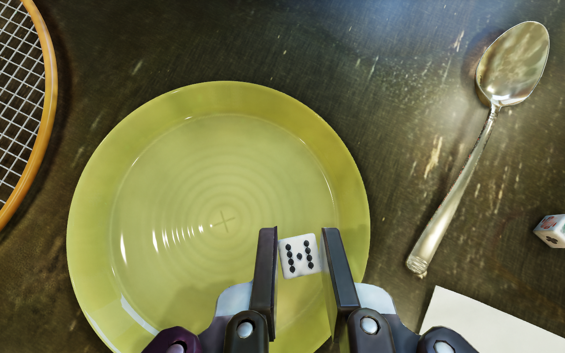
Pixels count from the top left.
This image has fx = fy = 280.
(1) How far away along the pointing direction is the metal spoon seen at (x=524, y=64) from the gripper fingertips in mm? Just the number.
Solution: 130
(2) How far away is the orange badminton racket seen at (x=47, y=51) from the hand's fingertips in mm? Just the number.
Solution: 228
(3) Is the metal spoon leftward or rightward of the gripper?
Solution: right
